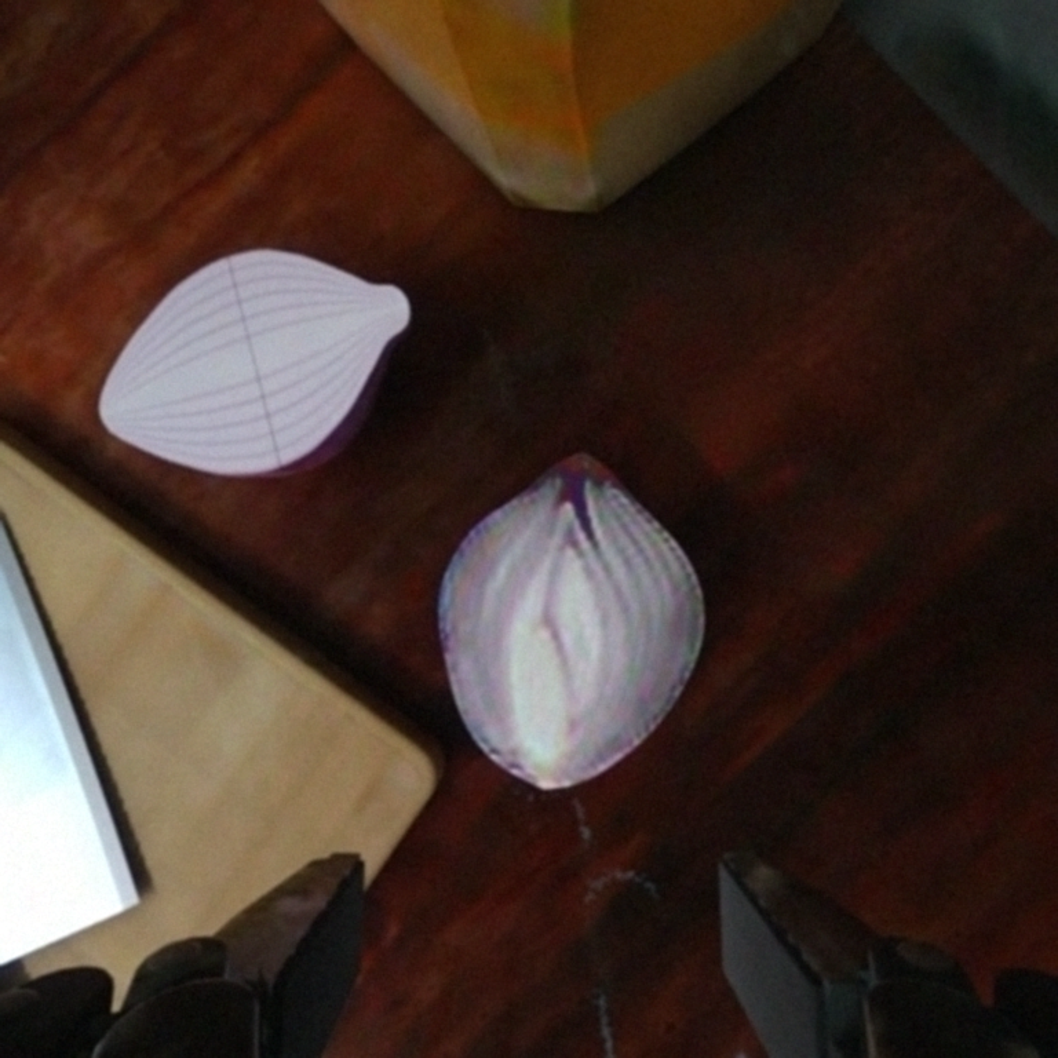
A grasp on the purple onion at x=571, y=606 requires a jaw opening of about 8.4 cm.
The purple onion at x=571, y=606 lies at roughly 17.8 cm from the camera.
